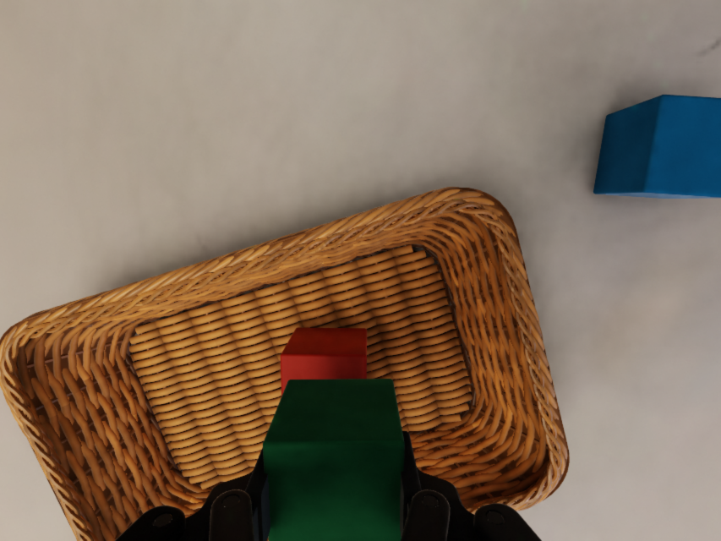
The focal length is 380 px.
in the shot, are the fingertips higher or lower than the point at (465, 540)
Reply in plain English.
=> The fingertips are higher in the shot.
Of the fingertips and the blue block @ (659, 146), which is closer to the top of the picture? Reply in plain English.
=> The blue block @ (659, 146) is nearer the top of the picture than the fingertips.
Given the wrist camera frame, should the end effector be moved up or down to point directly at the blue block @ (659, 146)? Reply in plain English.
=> Aiming the end effector at the blue block @ (659, 146) requires, in the camera image, a move up.
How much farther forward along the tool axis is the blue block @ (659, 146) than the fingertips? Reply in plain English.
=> Only counting the approach direction, the blue block @ (659, 146) is forward of the fingertip plane by 5.9 centimeters.
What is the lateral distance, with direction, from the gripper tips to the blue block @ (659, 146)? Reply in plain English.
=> Lining my fingers up with the blue block @ (659, 146) takes a sideways move of 16.8 centimeters right.
